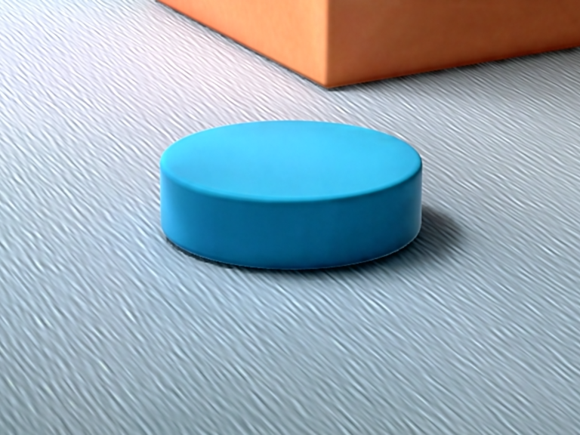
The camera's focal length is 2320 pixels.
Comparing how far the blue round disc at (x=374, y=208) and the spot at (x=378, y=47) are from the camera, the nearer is the blue round disc at (x=374, y=208).
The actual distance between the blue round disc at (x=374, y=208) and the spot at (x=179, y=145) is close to 2 inches.
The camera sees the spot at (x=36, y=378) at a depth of 15 inches.
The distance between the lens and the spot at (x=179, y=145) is 18 inches.
